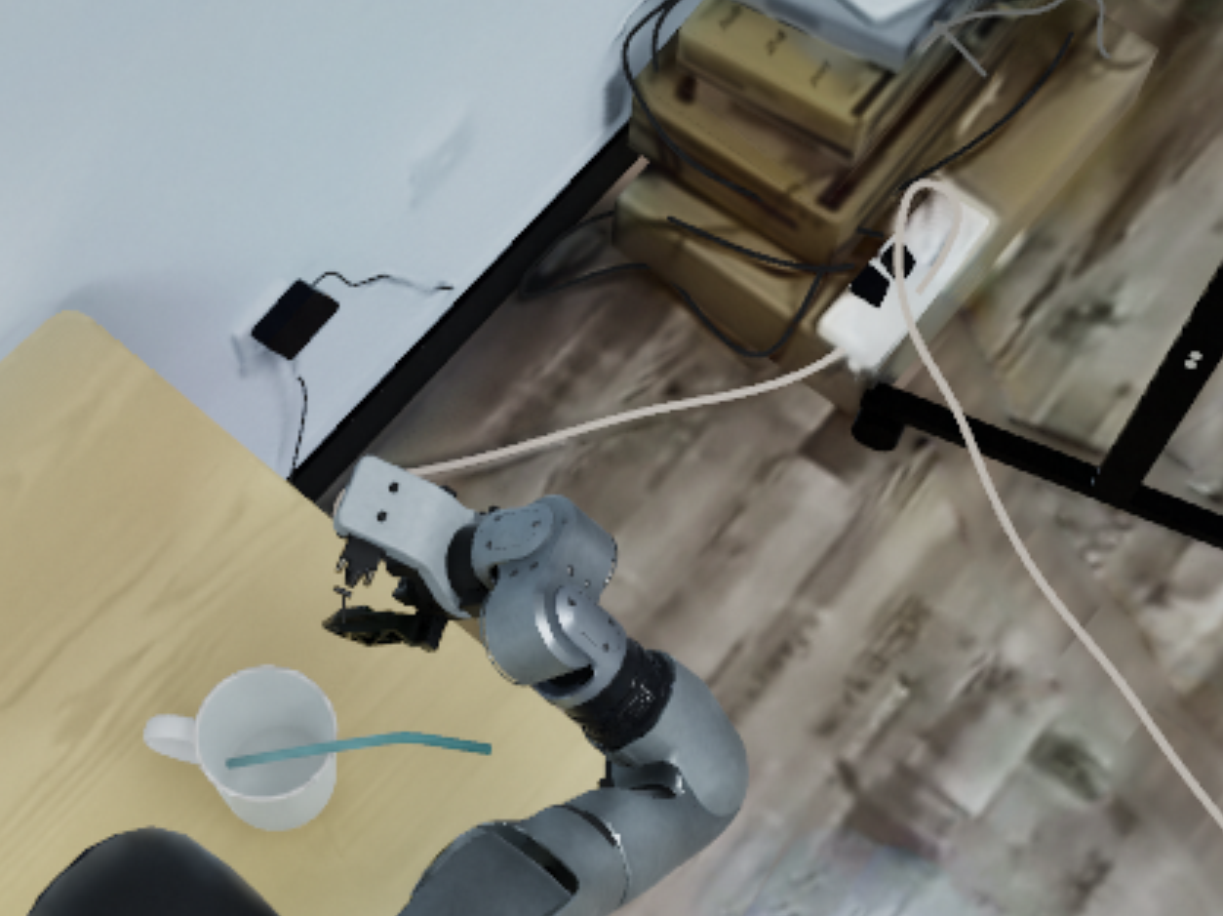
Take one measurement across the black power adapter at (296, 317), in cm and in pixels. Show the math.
True size ~ 7.3 cm
Edges: (269, 347), (321, 290)
Size in the image = sqrt((321 - 269)**2 + (347 - 290)**2) = 77 px
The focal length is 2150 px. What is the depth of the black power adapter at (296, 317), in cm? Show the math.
Distance from the camera = focal length * true size / size in the image = 2150 * 7.3 / 77 = 203.8 cm
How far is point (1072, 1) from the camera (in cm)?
247.2
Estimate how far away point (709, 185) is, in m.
2.389
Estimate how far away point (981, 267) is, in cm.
239.9
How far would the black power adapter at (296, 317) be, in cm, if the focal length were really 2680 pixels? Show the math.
Distance from the camera = focal length * true size / size in the image = 2680 * 7.3 / 77 = 254.1 cm
